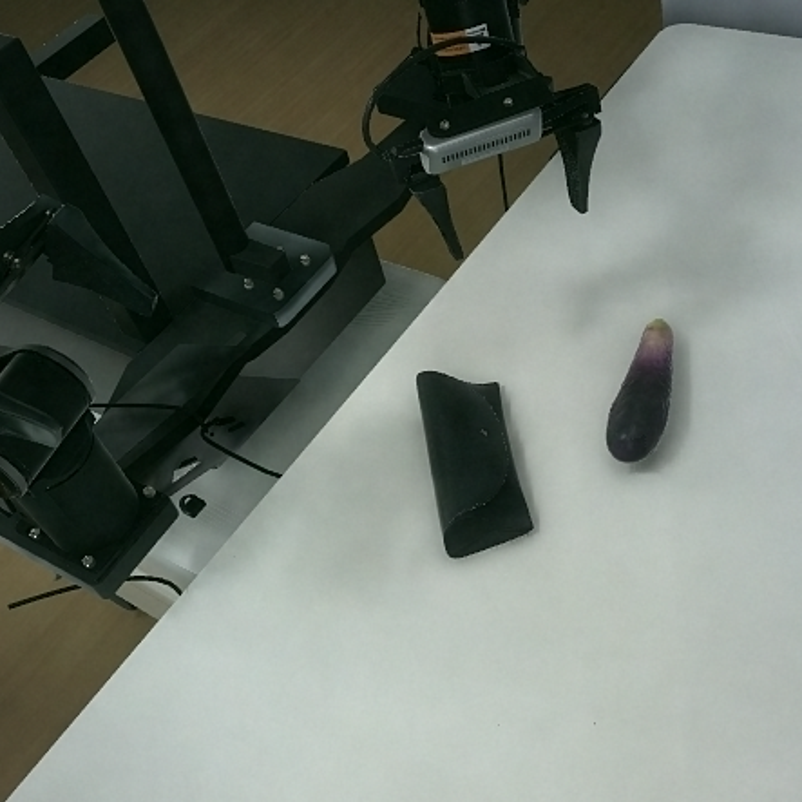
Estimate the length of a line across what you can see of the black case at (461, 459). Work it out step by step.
Actual size ≈ 7.1 cm
Edges: (430, 467), (512, 447)
Size in the image = √((512 - 430)² + (467 - 447)²) = 84 px
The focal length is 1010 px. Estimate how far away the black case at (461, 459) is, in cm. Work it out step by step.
Distance from the camera = focal length × actual size / size in the image = 1010 × 7.1 / 84 = 85.4 cm
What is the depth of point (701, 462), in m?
0.808
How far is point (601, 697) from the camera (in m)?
0.698
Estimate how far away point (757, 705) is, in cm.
67.4
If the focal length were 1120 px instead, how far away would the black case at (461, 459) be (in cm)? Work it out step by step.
Distance from the camera = focal length × actual size / size in the image = 1120 × 7.1 / 84 = 94.7 cm
